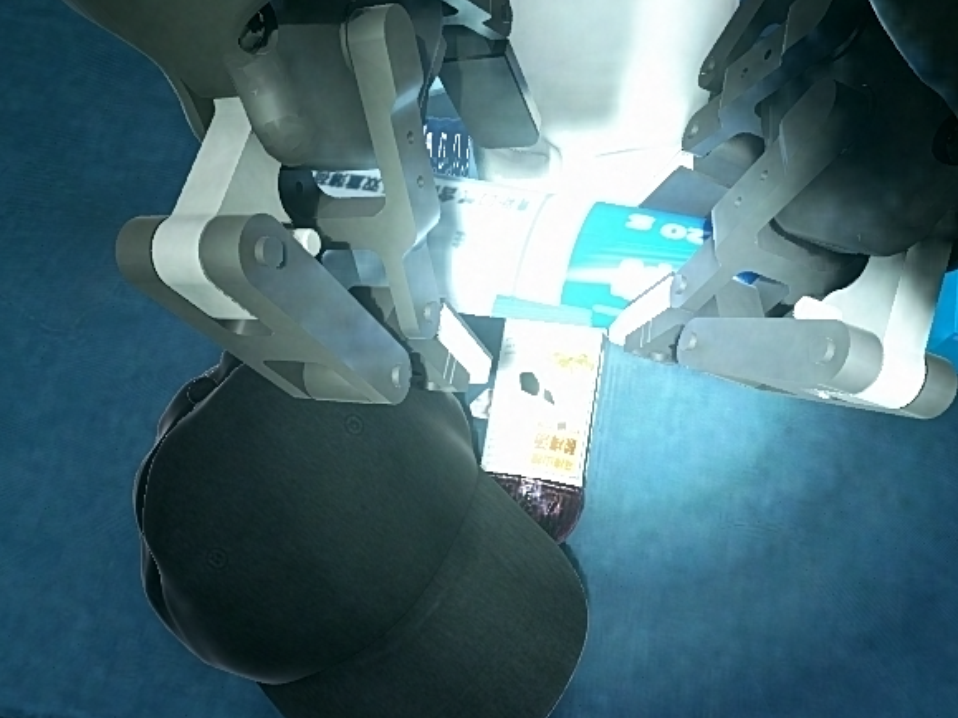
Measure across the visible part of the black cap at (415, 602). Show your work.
Physical size ≈ 23.4 cm
Edge pixels: (174, 397), (548, 716)
Size in pixels = sqrt((548 - 174)^2 + (716 - 397)^2) = 492 px
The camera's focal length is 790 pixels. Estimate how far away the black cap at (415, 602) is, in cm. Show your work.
Distance = focal length * physical size / size in pixels = 790 * 23.4 / 492 = 37.6 cm
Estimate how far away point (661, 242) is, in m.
0.225
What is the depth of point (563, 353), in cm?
46.3
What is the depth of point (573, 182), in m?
0.378
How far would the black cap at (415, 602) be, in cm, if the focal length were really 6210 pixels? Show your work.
Distance = focal length * physical size / size in pixels = 6210 * 23.4 / 492 = 295.4 cm
